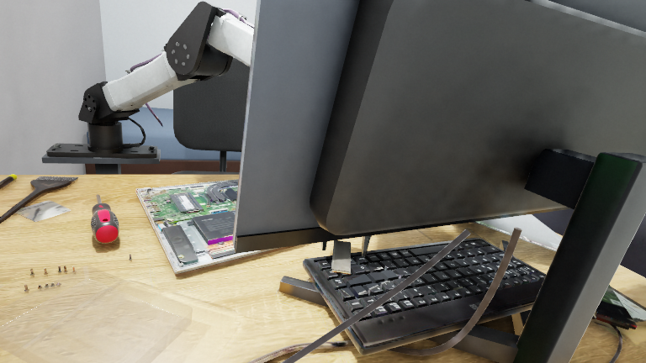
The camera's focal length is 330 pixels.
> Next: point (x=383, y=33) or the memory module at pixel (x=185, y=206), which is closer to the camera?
In the comparison between point (x=383, y=33) and the memory module at pixel (x=185, y=206), the closer to the camera is point (x=383, y=33).
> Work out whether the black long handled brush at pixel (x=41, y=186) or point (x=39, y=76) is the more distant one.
Given the black long handled brush at pixel (x=41, y=186) and point (x=39, y=76), the farther one from the lens is point (x=39, y=76).
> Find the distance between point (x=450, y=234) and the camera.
The estimated depth of point (x=450, y=234) from the camera is 575 millimetres.
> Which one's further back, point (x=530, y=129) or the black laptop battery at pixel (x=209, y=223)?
Of point (x=530, y=129) and the black laptop battery at pixel (x=209, y=223), the one with the larger depth is the black laptop battery at pixel (x=209, y=223).
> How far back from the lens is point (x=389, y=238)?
Measured from the camera, point (x=389, y=238) is 533 millimetres away.
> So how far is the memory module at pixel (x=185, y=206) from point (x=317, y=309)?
The direct distance between the memory module at pixel (x=185, y=206) and point (x=317, y=309) works out to 272 millimetres.
